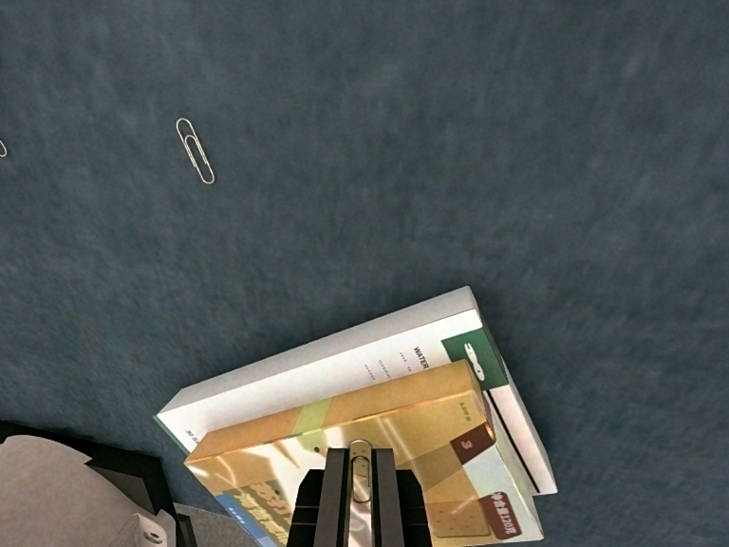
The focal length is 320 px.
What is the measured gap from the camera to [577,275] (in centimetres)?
13.6

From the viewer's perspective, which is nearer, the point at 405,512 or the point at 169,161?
the point at 405,512

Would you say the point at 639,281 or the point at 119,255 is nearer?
the point at 639,281

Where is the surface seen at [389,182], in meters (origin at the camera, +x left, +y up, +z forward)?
(-0.010, 0.038, 0.134)

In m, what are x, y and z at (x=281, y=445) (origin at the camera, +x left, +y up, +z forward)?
(0.039, -0.080, 0.150)

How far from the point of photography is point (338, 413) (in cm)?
14.4

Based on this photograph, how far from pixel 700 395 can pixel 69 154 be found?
0.318 meters

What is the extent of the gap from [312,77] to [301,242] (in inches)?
2.68

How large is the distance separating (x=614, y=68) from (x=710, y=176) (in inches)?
2.04

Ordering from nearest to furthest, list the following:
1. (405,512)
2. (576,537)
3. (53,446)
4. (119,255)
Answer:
1. (405,512)
2. (119,255)
3. (576,537)
4. (53,446)

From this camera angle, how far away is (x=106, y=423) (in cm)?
24.4

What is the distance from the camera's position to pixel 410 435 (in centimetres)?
13.2

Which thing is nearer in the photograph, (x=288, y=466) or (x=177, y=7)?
(x=177, y=7)

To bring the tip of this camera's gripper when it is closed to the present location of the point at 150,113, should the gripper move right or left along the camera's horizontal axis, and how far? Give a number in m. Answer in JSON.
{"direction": "left", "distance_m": 0.092}

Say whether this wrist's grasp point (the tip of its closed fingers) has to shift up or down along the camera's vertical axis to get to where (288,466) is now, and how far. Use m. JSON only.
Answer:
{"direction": "down", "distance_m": 0.029}

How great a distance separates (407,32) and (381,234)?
7.4 centimetres

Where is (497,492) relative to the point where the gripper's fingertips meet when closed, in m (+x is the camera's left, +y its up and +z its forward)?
(-0.057, -0.029, 0.041)

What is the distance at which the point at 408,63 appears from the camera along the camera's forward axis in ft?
0.381

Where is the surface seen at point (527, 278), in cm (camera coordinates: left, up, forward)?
(-7.1, -0.2, 14.0)

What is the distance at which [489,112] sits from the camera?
0.118 m

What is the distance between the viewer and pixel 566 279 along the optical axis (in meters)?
0.137

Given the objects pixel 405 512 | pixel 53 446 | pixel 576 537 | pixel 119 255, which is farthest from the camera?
pixel 53 446

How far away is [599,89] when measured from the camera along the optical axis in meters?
0.109

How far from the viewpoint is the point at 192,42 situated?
0.414ft

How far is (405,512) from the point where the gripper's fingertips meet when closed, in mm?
17

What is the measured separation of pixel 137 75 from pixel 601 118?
18.2 centimetres

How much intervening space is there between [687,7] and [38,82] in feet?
0.814
